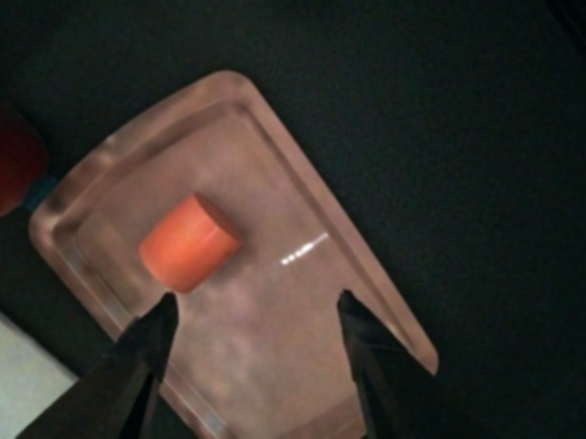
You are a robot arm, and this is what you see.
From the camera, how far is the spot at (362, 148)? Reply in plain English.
The camera is 189 mm from the spot at (362, 148).
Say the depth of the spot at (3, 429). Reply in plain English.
It's roughly 188 mm from the lens.
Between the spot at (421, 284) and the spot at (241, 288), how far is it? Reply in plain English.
Roughly 111 mm.
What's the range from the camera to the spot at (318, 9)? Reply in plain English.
Approximately 173 mm.
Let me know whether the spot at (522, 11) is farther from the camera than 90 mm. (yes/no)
Yes.
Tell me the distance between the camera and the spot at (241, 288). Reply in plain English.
It's roughly 190 mm from the lens.
